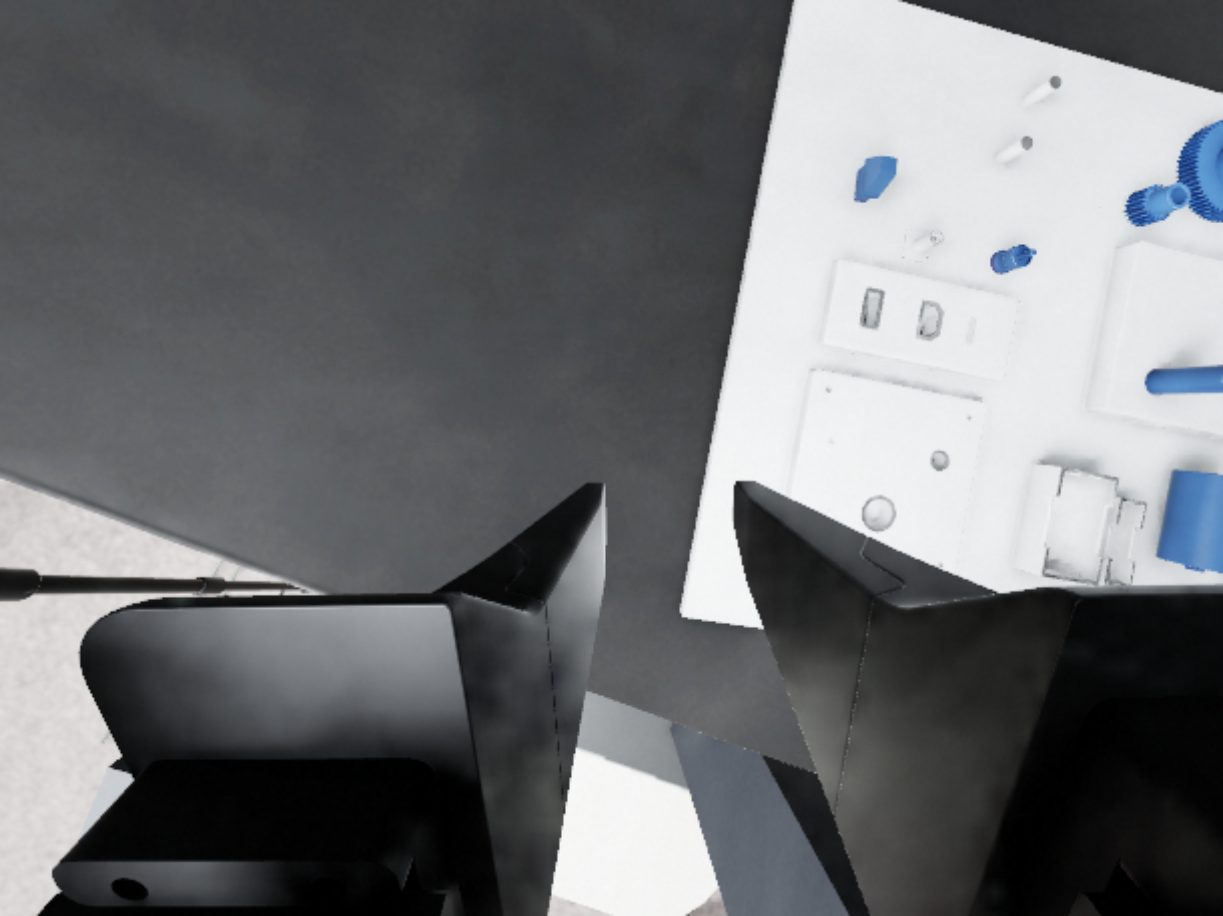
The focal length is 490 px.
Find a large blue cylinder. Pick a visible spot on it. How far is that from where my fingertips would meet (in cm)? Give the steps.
Where the fingertips would meet: at (670, 507), depth ~ 11.0 cm
Large blue cylinder: at (1185, 534), depth ~ 29.8 cm
Ahead = object depth - fingertip depth = 29.8 - 11.0 = 18.8 cm
Right of the fingertips ~ 33.4 cm
Down from the fingertips ~ 5.1 cm
Straight-line distance = sqrt(ahead**2 + right**2 + down**2) = sqrt(18.8**2 + 33.4**2 + 5.1**2) = 38.7 cm
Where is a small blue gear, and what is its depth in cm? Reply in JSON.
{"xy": [1151, 211], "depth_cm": 30.0}
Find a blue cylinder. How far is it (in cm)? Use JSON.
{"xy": [1175, 377], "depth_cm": 28.5}
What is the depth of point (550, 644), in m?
0.060
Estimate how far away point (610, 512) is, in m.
0.291
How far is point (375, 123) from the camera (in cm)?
27.3
